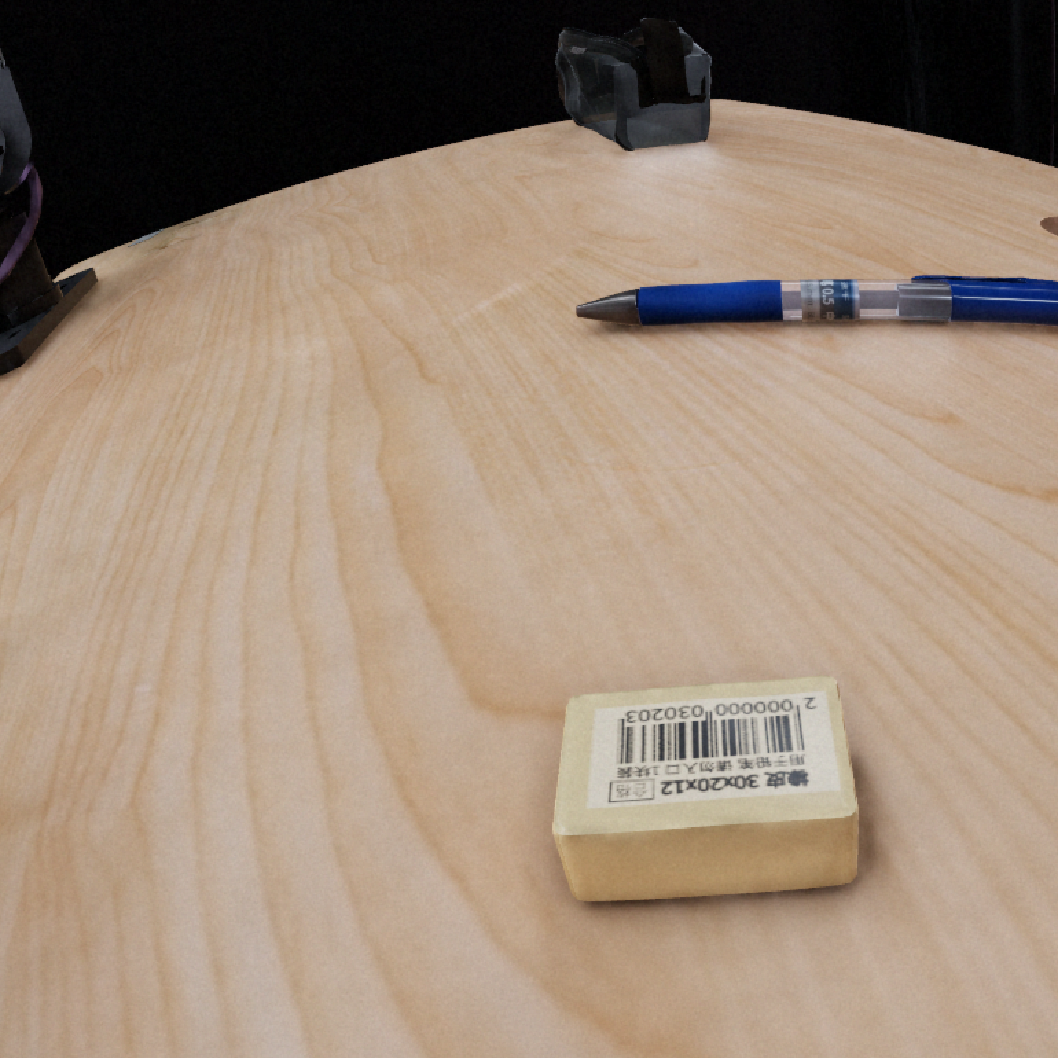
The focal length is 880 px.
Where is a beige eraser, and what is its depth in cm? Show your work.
Position in the image: (785, 816)
Edges: (555, 801), (853, 779)
Size in pixels = √((853 - 555)² + (801 - 779)²) = 299 px
Physical size ≈ 3.1 cm
Distance = focal length · physical size / size in pixels = 880 · 3.1 / 299 = 9.1 cm
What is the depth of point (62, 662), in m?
0.152
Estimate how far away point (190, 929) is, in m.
0.101
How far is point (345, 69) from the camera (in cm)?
118.4
